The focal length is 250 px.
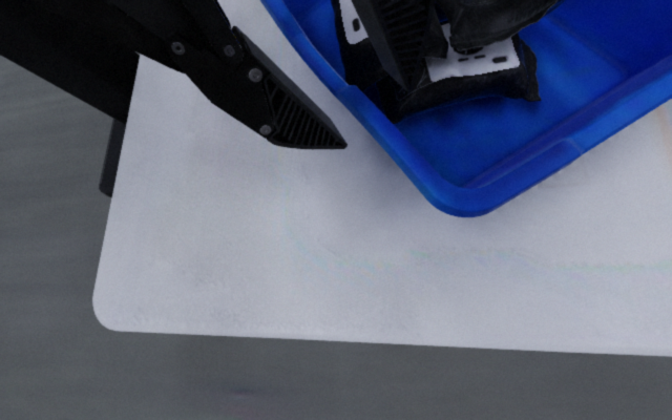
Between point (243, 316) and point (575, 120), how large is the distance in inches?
11.77

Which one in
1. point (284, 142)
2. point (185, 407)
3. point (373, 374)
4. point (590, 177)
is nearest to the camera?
point (284, 142)

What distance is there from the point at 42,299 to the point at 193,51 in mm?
1883

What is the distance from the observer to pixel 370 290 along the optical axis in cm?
21.2

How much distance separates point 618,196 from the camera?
0.623 ft

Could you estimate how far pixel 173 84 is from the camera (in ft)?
1.028

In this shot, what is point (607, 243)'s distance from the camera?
185mm

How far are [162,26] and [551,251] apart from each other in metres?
0.262

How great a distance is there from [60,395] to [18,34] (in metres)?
1.427

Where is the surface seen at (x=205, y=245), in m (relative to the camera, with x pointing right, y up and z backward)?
(-0.133, -0.036, -0.254)

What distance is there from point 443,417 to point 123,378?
1.269m

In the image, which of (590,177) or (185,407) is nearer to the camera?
(590,177)

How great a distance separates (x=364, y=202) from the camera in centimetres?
23.0

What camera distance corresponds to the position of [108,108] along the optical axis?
29.83 inches

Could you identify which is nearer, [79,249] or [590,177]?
[590,177]

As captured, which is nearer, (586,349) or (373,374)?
(586,349)

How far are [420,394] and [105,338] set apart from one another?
1.340m

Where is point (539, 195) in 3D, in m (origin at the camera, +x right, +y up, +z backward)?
(0.164, 0.011, -0.201)

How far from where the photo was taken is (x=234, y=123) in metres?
0.280

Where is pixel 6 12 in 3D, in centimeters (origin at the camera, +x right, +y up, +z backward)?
(-63.0, 37.9, -47.7)

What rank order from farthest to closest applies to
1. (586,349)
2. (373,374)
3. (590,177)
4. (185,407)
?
(185,407), (373,374), (590,177), (586,349)

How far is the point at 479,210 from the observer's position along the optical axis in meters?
0.134

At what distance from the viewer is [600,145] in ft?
0.657
